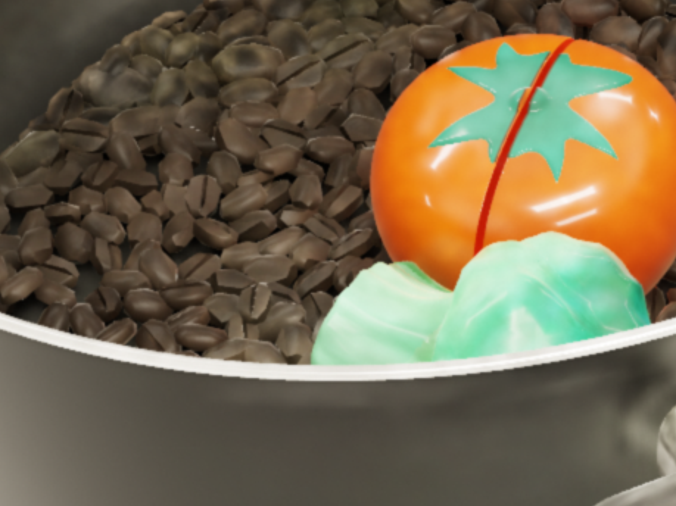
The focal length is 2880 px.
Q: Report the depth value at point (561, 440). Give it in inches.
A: 15.8 in
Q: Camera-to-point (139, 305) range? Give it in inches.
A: 21.4 in
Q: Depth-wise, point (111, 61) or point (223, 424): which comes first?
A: Point (223, 424)
